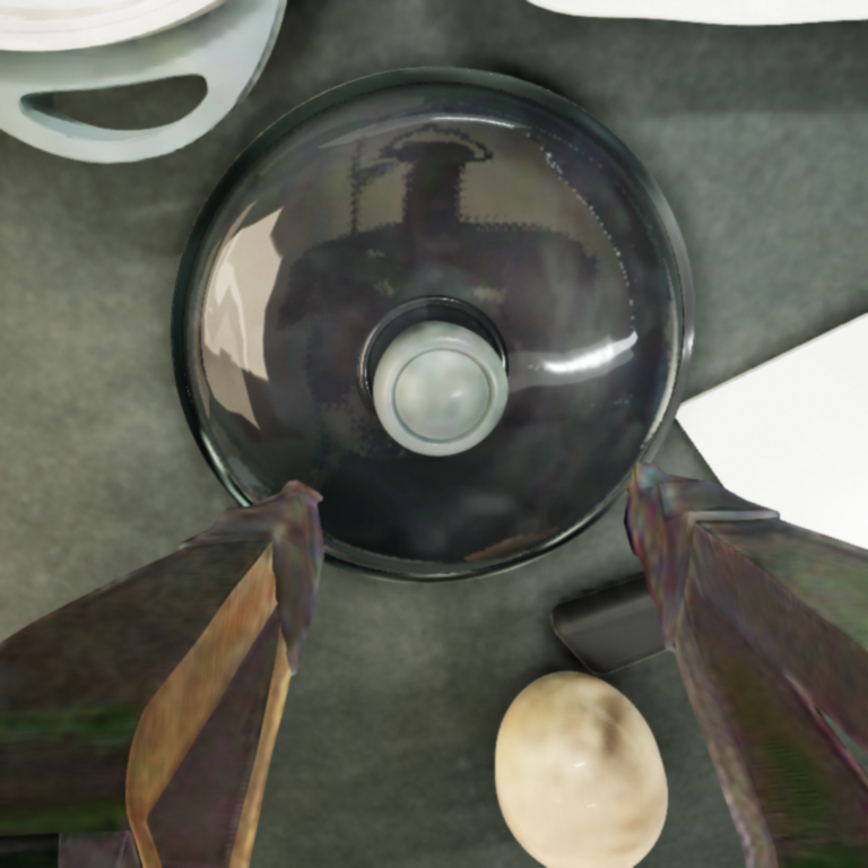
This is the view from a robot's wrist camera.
I need to line up with the potato at column 581, row 762. How far sideways? A rough figure will do.
right by 0.03m
In order to align with the spot at pixel column 654, row 631, should the arm translate left or right?
right
Is the target, the spot at pixel column 167, row 378, left or right of where the fingers are?
left
Please estimate the fingertips' distance from the black round lid at column 422, row 302. A rough figure will do.
about 0.05m
My fingers vs the spot at pixel column 7, row 62: how far apart, left to right? A rough figure will do.
left by 0.07m
